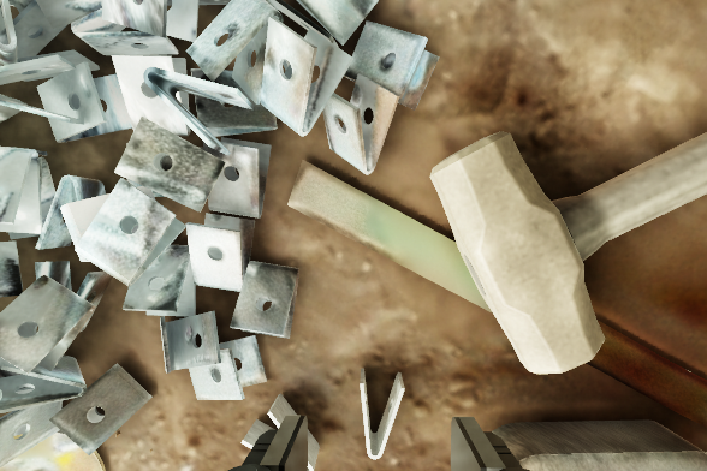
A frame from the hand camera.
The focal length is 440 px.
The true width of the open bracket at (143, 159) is 1.1 inches.
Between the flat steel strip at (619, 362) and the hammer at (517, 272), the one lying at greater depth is the flat steel strip.
